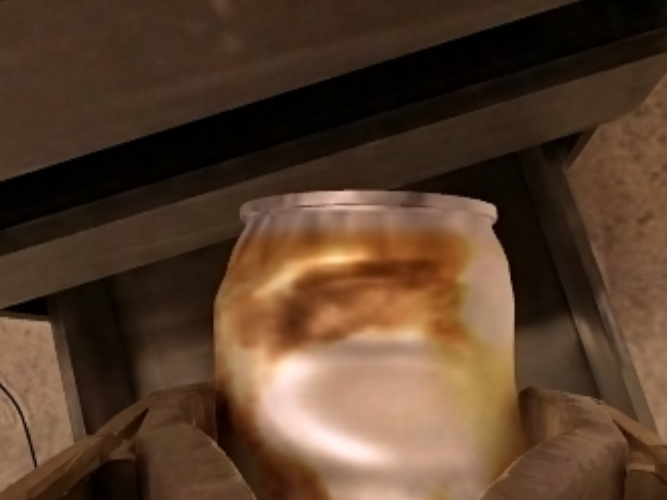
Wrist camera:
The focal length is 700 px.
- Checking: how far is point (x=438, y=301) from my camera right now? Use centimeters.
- About 13.0 centimetres
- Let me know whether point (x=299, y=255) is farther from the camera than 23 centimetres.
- No
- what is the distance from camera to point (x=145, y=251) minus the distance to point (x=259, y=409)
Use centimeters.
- About 38.5 centimetres
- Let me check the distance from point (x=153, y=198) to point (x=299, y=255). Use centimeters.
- About 31.9 centimetres
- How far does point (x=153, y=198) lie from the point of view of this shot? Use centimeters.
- About 42.9 centimetres
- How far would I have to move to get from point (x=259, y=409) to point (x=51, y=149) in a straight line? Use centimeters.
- About 22.0 centimetres
